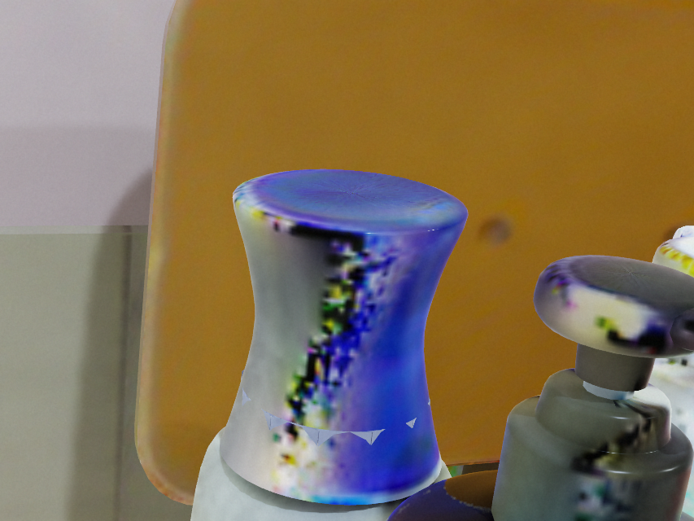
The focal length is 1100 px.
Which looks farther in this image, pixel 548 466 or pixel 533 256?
pixel 533 256

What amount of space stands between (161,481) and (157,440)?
0.01 meters

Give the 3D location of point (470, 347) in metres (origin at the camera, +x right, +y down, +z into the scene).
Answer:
(0.049, 0.034, 0.434)

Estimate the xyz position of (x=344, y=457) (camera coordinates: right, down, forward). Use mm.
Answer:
(-1, 44, 242)

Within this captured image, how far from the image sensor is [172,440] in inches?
14.64

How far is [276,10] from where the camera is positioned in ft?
1.23

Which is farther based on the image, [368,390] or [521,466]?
[368,390]

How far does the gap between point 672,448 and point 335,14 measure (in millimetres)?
238

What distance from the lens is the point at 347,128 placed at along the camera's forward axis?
0.40 m

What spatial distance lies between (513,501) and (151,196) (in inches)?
7.99

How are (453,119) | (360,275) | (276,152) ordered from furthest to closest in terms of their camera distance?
(453,119)
(276,152)
(360,275)

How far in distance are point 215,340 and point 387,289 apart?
15.7 cm

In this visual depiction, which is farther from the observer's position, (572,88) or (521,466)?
(572,88)

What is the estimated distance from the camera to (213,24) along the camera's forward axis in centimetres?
36.1

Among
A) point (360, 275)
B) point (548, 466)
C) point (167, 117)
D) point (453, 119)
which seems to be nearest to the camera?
point (548, 466)

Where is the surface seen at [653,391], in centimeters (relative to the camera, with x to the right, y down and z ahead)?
(5.5, 2.4, 19.8)

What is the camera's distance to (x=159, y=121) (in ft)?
1.17

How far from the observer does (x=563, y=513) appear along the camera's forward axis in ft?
0.61

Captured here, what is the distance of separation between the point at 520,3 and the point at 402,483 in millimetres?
237

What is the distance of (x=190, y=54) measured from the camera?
0.36m

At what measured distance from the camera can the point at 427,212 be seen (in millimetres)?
234

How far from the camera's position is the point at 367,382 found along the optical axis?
0.24m

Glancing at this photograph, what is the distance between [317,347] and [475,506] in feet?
0.17
